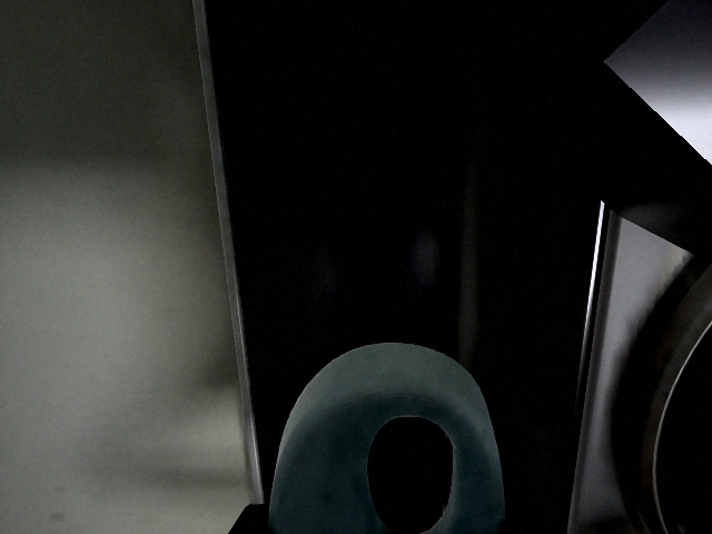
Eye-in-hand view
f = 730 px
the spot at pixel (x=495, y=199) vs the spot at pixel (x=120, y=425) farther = spot at pixel (x=120, y=425)
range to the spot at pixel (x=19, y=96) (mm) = 147
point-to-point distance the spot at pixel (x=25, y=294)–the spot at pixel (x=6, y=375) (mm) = 24
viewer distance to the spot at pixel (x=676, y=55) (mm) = 81
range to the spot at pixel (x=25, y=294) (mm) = 167
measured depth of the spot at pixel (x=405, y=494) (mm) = 185
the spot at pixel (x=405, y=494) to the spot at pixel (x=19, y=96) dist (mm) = 128
